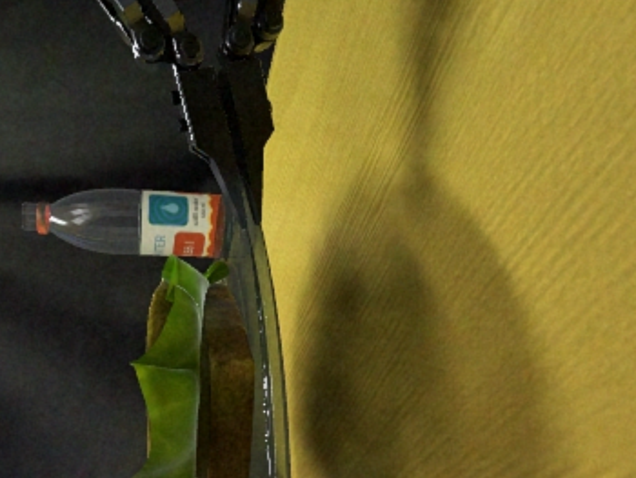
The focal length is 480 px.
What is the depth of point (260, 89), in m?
0.18
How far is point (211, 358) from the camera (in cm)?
17.9
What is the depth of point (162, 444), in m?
0.16
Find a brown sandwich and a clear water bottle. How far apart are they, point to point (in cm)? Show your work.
Brown sandwich: at (213, 353), depth ~ 18.2 cm
Clear water bottle: at (102, 208), depth ~ 45.4 cm
Gap across the image ~ 17.3 cm
Depth gap = 45.4 - 18.2 = 27.2 cm
Total distance = sqrt(gap across the image**2 + depth gap**2) = sqrt(17.3**2 + 27.2**2) = 32.2 cm
